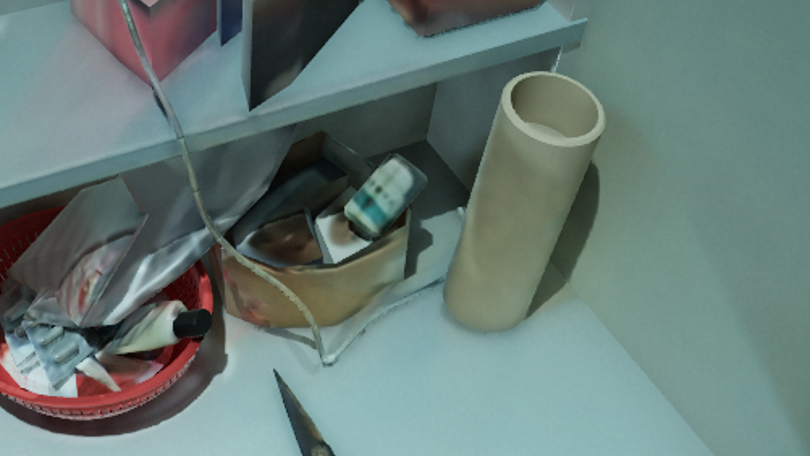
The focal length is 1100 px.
Q: Teleop here, how wide is the beige tube at x=563, y=115 so I can set the jaws? Give it in inches.
A: roughly 2.5 inches
Q: Please give distance of the beige tube at x=563, y=115 from the blister card at x=57, y=342. Give it in inches.
A: roughly 14.3 inches
Q: How far does the camera sit from the blister card at x=57, y=342? Give it in inches.
A: roughly 28.6 inches
